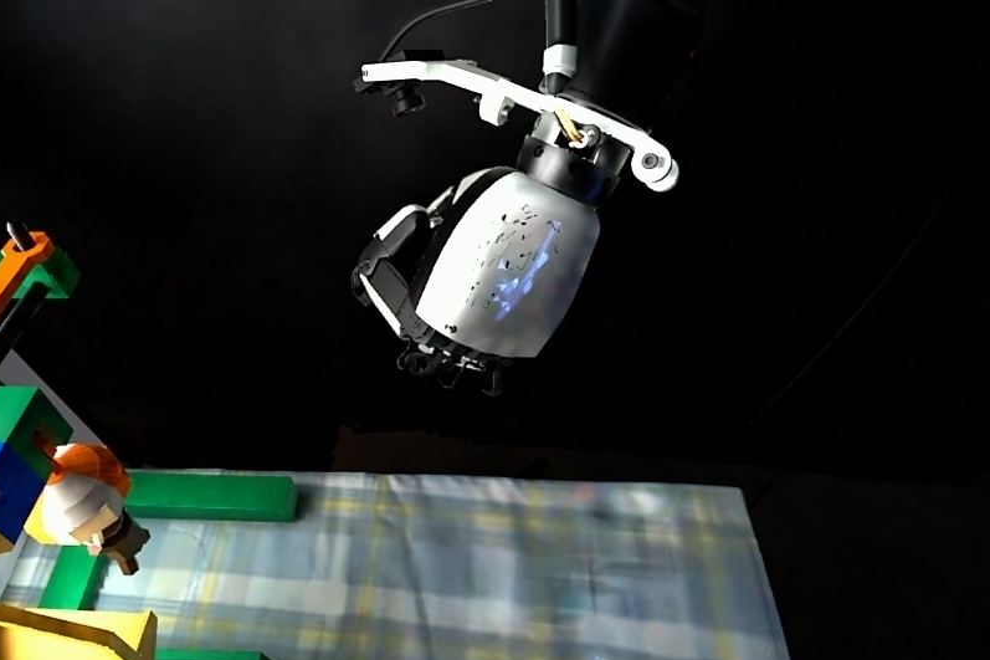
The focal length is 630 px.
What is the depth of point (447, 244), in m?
0.29
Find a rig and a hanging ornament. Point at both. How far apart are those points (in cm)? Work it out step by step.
Rig: at (153, 494), depth ≈ 44.2 cm
Hanging ornament: at (95, 486), depth ≈ 26.8 cm
Offset across the image ≈ 6.5 cm
Depth offset = 44.2 - 26.8 = 17.4 cm
Straight-line distance = sqrt(offset across the image^2 + depth offset^2) = sqrt(6.5^2 + 17.4^2) = 18.6 cm
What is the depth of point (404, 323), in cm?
31.8
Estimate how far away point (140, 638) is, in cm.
26.7
